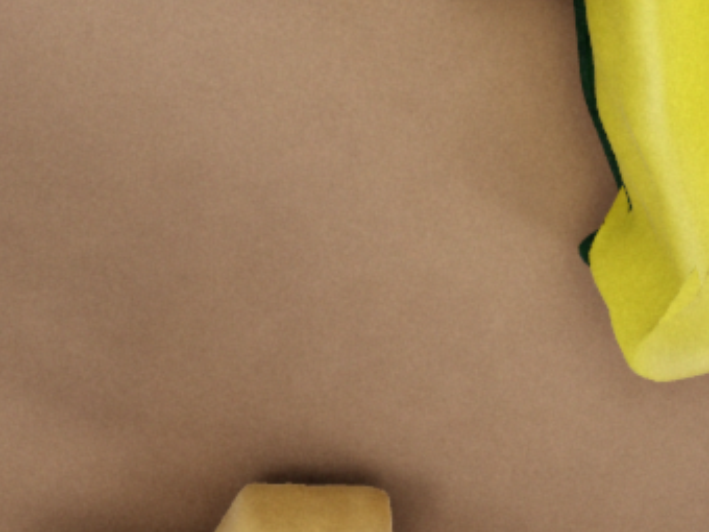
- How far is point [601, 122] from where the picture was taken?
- Approx. 0.108m
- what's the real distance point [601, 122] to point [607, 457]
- Approx. 0.056m
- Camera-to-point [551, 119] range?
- Approx. 0.110m
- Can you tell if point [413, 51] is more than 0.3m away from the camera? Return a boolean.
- False
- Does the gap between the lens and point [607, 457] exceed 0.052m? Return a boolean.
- True
